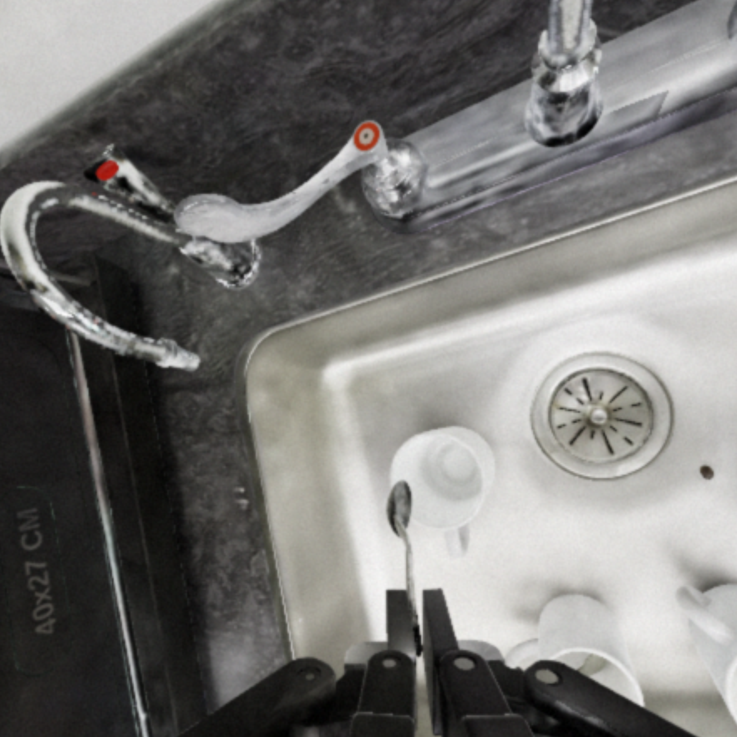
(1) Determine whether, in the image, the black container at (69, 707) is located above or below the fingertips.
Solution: below
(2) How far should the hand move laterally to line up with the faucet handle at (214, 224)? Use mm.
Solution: left: 100
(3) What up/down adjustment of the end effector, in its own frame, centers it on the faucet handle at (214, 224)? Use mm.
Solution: up: 167
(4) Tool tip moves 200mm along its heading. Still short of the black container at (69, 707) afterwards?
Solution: nope
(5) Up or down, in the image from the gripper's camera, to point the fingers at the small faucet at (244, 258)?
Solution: up
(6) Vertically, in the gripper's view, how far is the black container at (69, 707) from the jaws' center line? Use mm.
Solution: down: 103
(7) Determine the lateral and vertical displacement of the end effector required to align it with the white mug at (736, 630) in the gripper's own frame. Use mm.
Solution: right: 224 and down: 81
